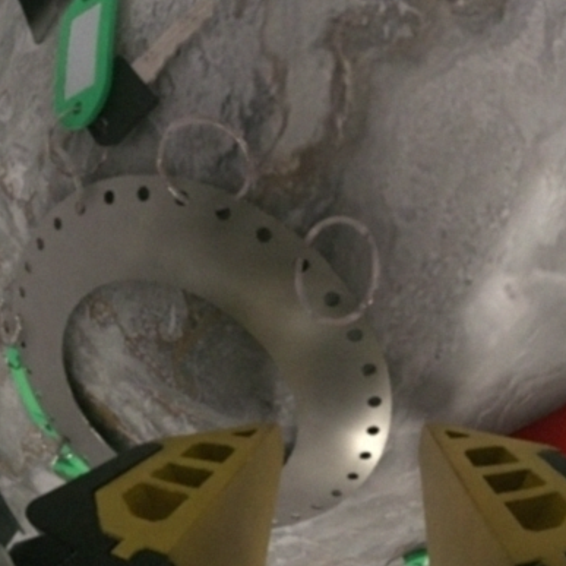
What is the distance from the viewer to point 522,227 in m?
0.07

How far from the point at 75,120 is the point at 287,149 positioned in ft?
0.19

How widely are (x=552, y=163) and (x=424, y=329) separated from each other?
2.19 inches

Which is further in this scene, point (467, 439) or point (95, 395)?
point (95, 395)

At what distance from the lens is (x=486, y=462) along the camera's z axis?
0.06 m

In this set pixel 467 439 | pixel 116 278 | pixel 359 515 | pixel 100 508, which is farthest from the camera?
pixel 359 515

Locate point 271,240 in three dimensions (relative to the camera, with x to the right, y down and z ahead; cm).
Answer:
(-0.3, -1.0, 8.1)

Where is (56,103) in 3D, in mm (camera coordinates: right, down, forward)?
(-68, -49, 76)

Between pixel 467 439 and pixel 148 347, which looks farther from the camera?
pixel 148 347

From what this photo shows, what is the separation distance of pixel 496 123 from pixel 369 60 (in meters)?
0.03

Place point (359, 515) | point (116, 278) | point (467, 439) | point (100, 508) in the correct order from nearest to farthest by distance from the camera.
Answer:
point (100, 508) → point (467, 439) → point (116, 278) → point (359, 515)

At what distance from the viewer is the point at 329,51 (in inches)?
2.62

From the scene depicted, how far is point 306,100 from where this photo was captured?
0.234 feet

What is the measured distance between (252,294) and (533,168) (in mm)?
77

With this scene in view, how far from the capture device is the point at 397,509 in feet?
0.36

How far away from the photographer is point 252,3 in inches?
2.58

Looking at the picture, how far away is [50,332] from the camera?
102 millimetres

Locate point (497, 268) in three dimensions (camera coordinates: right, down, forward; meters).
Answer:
(0.054, -0.003, 0.075)

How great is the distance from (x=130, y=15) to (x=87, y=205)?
55mm

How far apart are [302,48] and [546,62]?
62mm

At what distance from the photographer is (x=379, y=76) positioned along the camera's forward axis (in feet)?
0.22

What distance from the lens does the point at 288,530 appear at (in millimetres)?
127
